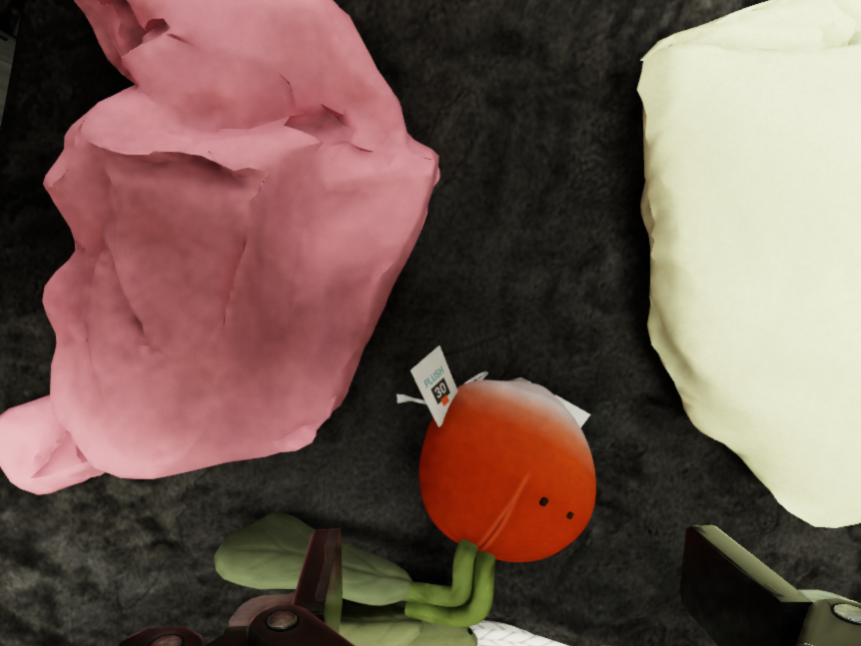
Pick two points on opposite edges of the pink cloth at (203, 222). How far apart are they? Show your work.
True size ≈ 13.1 cm
Opposite edges: (52, 201), (411, 252)
Size in pixels = √((411 − 52)² + (252 − 201)²) = 363 px
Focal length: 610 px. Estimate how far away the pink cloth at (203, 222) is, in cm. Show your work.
Depth = focal length × true size / size in pixels = 610 × 13.1 / 363 = 22.0 cm
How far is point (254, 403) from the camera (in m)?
0.24
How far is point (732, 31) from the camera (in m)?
0.23
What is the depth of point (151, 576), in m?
0.30
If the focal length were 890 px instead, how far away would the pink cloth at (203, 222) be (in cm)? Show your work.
Depth = focal length × true size / size in pixels = 890 × 13.1 / 363 = 32.1 cm
